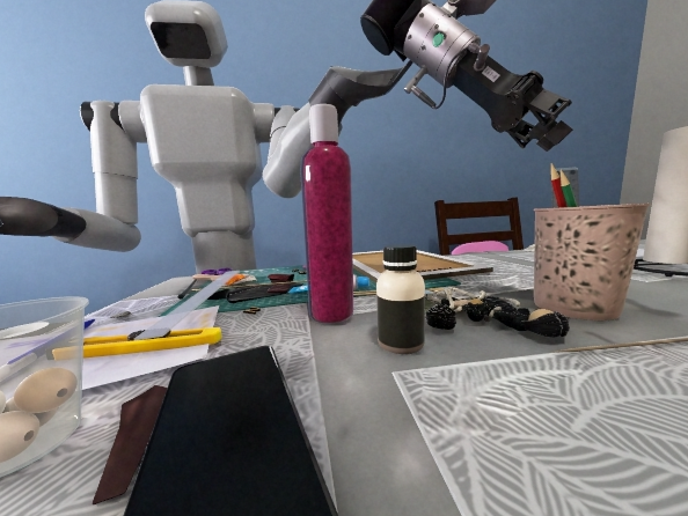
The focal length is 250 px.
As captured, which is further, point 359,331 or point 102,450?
point 359,331

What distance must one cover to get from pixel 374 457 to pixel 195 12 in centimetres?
86.2

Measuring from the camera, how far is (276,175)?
50.9cm

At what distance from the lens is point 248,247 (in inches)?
29.94

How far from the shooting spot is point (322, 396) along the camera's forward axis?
17.4 centimetres

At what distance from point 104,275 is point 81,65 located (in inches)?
31.21

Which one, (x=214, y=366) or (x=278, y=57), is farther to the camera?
(x=278, y=57)

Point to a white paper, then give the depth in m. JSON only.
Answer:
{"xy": [92, 366], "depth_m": 0.221}

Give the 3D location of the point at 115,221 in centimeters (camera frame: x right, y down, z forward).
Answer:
(-57.4, -9.0, 64.7)

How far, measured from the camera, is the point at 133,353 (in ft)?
0.786

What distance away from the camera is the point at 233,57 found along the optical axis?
3.389 ft

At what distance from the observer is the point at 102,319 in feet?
1.139

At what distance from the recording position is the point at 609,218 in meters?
0.237

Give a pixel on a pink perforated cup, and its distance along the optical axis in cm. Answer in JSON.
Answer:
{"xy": [565, 280], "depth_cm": 26.6}

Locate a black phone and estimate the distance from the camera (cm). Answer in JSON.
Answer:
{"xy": [236, 476], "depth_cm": 11.0}

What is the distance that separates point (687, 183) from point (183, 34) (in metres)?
1.008

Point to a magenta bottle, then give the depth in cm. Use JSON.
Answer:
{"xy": [332, 163], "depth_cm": 25.2}

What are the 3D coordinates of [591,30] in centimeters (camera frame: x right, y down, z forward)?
(124.9, -114.2, 127.1)

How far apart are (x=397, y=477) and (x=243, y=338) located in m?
0.201

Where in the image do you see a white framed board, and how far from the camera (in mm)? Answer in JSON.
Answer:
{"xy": [460, 265], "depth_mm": 539}

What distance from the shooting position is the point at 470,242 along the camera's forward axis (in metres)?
1.122

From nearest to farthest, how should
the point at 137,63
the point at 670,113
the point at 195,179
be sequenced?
the point at 195,179 < the point at 137,63 < the point at 670,113
